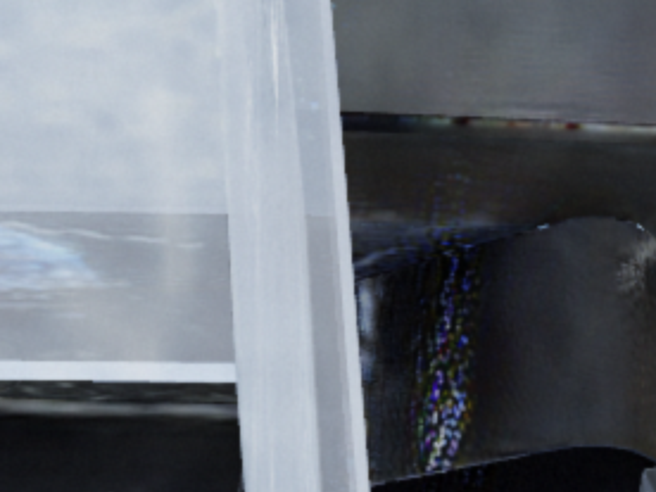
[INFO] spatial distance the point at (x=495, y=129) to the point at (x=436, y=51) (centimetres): 2.0
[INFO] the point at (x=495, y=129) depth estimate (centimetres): 29.4
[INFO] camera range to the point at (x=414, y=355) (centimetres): 28.5
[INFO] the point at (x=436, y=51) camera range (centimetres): 29.8
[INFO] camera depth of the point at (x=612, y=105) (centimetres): 29.4
